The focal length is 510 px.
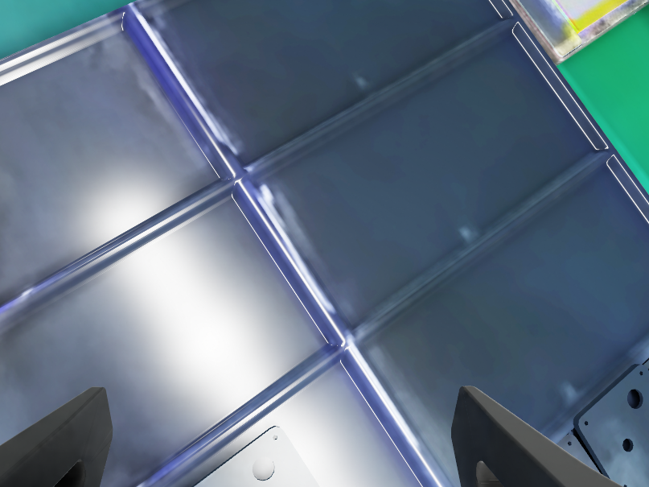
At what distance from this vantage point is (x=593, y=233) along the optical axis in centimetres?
25.2

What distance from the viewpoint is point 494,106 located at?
25.2 cm

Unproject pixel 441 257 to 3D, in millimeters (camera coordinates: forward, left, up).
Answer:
(229, -52, -6)

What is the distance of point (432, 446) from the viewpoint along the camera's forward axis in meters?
0.211

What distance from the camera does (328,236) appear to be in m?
0.217

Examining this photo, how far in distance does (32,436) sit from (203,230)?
128 millimetres

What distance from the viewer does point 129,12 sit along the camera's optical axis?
0.210 m

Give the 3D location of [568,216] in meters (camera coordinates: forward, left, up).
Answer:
(0.250, -0.116, 0.013)

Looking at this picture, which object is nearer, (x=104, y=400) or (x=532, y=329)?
(x=104, y=400)

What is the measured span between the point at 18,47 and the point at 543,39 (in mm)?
296

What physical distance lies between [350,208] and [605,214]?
130mm

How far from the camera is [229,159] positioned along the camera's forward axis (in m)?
0.208

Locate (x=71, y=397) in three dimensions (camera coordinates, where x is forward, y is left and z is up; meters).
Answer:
(0.180, 0.093, -0.056)

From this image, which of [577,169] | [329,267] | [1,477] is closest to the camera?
[1,477]

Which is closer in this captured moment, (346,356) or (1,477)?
(1,477)

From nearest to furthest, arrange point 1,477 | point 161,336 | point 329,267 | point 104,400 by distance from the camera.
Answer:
point 1,477 → point 104,400 → point 161,336 → point 329,267

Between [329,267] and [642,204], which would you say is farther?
[642,204]

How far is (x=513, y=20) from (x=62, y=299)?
0.247 metres

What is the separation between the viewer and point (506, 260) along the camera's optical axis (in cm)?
23.7

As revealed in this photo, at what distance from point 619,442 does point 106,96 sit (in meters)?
0.262

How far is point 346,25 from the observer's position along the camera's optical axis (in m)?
0.241

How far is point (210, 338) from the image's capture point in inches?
7.74

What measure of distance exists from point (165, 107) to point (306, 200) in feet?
0.236
